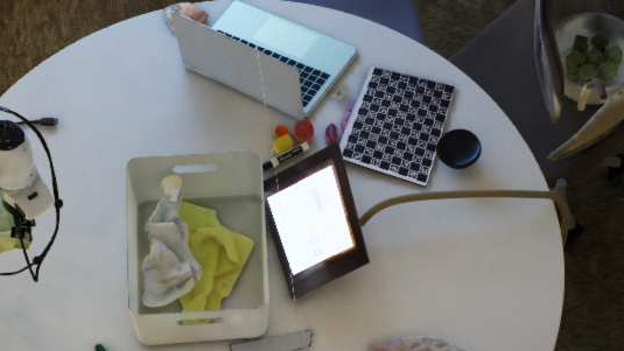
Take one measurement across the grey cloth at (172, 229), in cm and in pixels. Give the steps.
Actual size ≈ 27.9 cm
Edges: (172, 174), (172, 302)
Size in the image = 302 - 174 = 128 px
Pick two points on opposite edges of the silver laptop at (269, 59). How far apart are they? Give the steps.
Actual size ≈ 39.4 cm
Edges: (172, 20), (332, 85)
Size in the image = √((332 - 172)² + (85 - 20)²) = 173 px
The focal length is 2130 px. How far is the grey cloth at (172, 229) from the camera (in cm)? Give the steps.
Depth = focal length × actual size / size in the image = 2130 × 27.9 / 128 = 464.3 cm
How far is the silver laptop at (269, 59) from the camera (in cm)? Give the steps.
Depth = focal length × actual size / size in the image = 2130 × 39.4 / 173 = 485.1 cm
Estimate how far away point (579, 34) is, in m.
5.099
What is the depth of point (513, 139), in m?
4.689
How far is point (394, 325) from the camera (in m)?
4.465
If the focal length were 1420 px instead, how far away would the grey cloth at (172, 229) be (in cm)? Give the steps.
Depth = focal length × actual size / size in the image = 1420 × 27.9 / 128 = 309.5 cm
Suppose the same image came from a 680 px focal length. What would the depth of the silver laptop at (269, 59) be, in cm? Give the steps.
Depth = focal length × actual size / size in the image = 680 × 39.4 / 173 = 154.9 cm
